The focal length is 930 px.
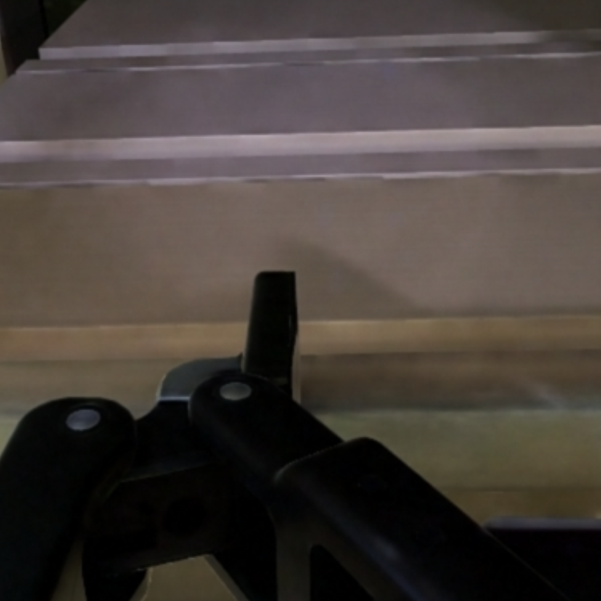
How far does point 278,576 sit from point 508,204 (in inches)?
8.25

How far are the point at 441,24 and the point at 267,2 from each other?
0.118 m

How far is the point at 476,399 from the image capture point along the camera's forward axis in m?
0.164

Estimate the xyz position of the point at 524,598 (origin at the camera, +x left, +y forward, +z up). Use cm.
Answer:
(-1.9, 8.0, -2.6)

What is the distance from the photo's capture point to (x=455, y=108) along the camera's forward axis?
0.378 metres

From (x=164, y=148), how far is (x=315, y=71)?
0.101 metres

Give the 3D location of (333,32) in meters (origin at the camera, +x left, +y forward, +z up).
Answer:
(-0.017, 0.490, 0.139)

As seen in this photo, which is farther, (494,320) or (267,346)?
(494,320)

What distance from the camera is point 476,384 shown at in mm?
167

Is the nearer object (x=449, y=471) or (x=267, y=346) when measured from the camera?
(x=267, y=346)

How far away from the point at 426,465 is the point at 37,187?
207mm

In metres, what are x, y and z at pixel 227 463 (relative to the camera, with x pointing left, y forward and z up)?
(0.009, 0.110, -0.019)

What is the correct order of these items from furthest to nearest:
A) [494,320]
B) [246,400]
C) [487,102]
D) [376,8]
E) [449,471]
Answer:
[376,8] → [487,102] → [494,320] → [449,471] → [246,400]

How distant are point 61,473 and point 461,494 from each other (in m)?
0.093

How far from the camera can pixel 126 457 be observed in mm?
110

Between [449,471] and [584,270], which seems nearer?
[449,471]

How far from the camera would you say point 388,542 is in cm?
8.6

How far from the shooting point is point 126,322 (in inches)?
9.43

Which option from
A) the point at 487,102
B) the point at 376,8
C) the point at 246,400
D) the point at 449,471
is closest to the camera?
the point at 246,400

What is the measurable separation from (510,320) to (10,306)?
0.131 meters

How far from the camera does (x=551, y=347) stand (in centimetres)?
23.6

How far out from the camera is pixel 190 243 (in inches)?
10.97

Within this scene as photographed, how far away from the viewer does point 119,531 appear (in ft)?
0.376
